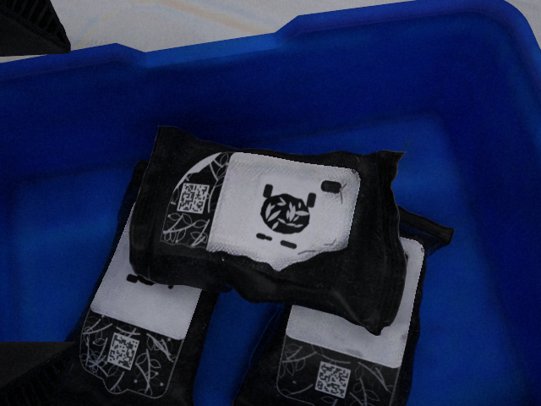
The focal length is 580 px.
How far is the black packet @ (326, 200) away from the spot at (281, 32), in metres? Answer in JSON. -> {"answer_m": 0.094}
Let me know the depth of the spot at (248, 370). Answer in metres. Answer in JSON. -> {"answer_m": 0.290}
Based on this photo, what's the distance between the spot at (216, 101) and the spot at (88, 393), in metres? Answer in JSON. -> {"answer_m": 0.165}
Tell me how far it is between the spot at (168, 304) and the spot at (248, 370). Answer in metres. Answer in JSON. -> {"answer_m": 0.052}
